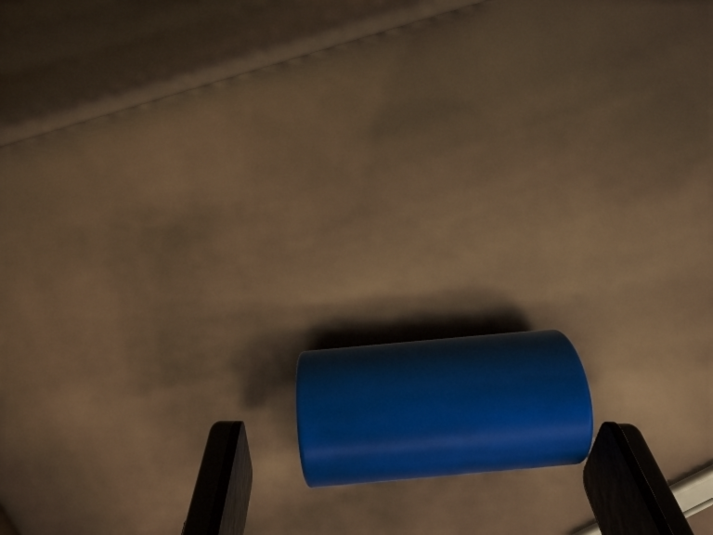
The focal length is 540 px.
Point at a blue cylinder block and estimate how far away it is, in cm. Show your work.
Location: (508, 393)
Edge pixels: (296, 420), (590, 394)
Apparent size = sqrt((590 - 296)**2 + (420 - 394)**2) = 295 px
Actual size ~ 5.7 cm
Distance from the camera = focal length * actual size / apparent size = 540 * 5.7 / 295 = 10.4 cm
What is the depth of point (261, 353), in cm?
13.0
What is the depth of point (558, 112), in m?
0.115
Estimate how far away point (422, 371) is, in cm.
10.8
